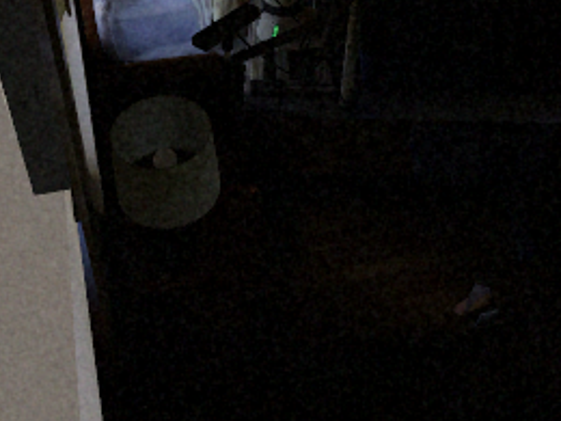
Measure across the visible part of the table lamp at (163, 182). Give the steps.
Real span ~ 26.5 cm
Endpoints: (116, 189), (219, 175)
Apparent span = sqrt((219 - 116)**2 + (189 - 175)**2) = 104 px
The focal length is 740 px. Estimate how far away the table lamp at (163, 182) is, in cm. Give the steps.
Distance = focal length * real span / apparent span = 740 * 26.5 / 104 = 188.6 cm
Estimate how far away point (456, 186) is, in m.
2.886
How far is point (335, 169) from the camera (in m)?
3.083
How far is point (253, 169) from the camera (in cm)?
278.2
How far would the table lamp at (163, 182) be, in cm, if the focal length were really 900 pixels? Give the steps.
Distance = focal length * real span / apparent span = 900 * 26.5 / 104 = 229.3 cm
